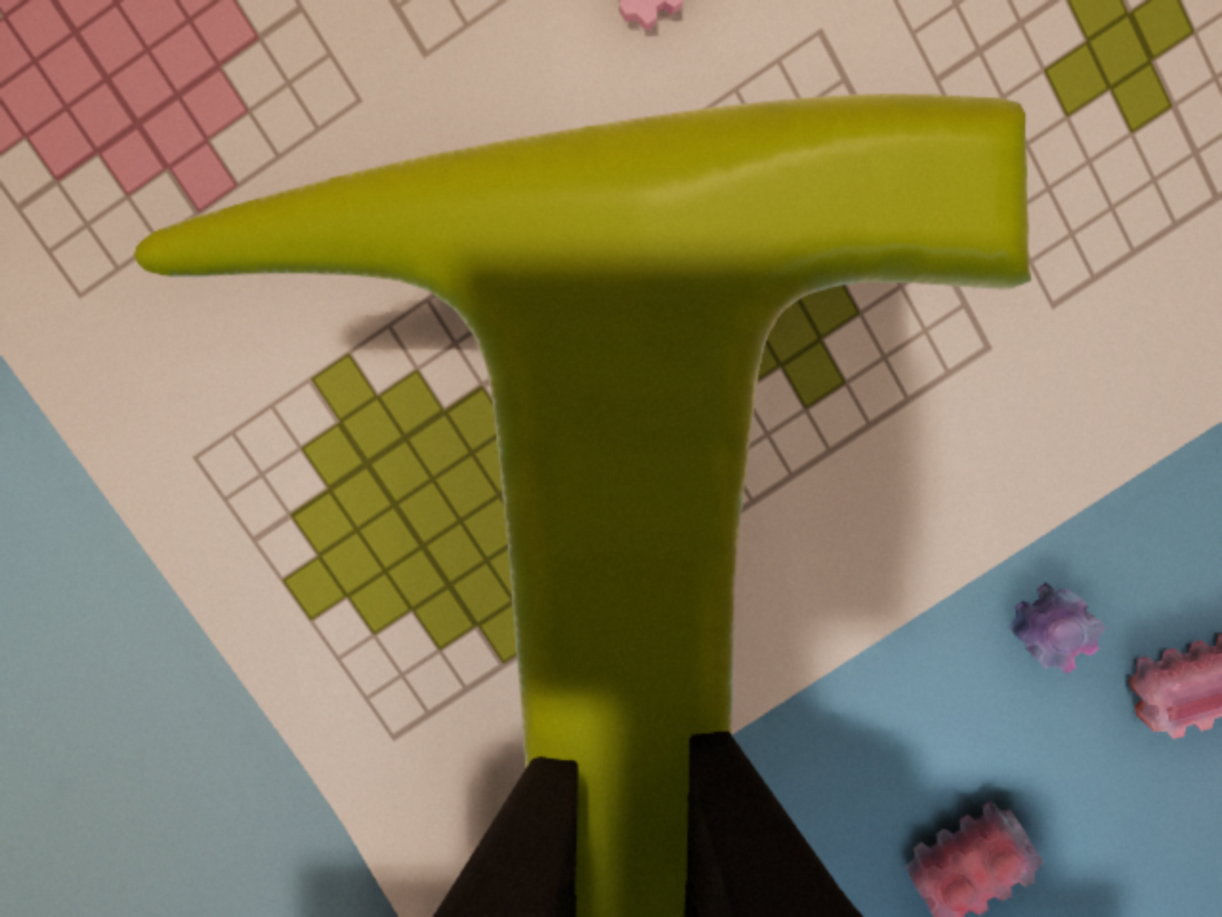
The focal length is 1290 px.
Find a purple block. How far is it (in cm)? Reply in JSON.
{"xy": [1072, 629], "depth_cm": 16.5}
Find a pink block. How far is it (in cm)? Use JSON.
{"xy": [1169, 692], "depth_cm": 17.0}
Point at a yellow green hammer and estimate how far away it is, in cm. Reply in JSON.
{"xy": [568, 243], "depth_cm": 9.6}
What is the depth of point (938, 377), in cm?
16.6
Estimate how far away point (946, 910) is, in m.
0.17
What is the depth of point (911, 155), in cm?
9.3
